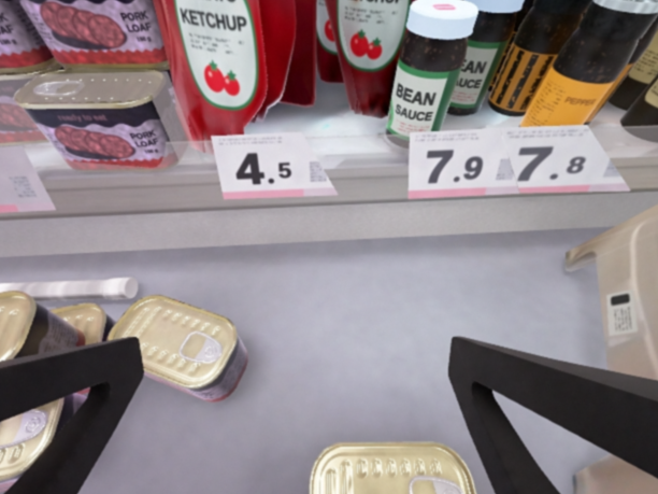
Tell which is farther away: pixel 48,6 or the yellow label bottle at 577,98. The yellow label bottle at 577,98, it's more distant.
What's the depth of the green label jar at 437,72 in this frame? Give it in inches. Close to 8.7 inches.
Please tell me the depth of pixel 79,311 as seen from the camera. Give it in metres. Around 0.246 metres.
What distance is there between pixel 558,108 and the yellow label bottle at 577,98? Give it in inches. Looks like 0.5 inches.
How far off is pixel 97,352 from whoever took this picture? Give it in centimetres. 7.6 centimetres from the camera.
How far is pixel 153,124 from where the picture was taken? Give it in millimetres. About 221 millimetres from the camera.
